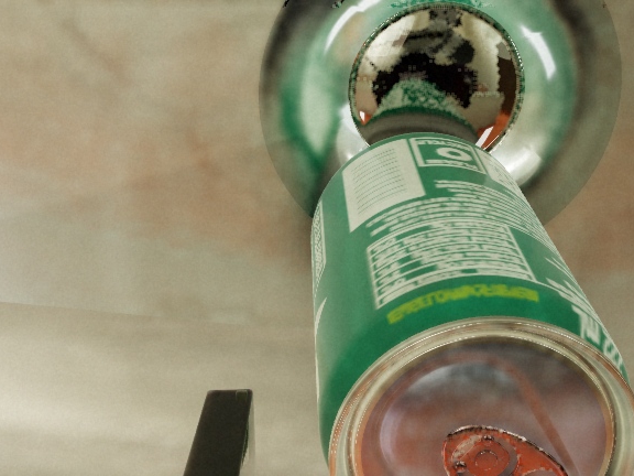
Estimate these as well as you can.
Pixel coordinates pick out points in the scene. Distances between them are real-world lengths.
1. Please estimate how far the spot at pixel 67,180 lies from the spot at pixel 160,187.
About 24 mm.
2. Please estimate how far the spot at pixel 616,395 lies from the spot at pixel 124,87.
About 142 mm.
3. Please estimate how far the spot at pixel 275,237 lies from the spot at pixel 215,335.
About 33 mm.
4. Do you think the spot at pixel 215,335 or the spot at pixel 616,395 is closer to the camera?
The spot at pixel 616,395.
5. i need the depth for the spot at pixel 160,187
About 254 mm.
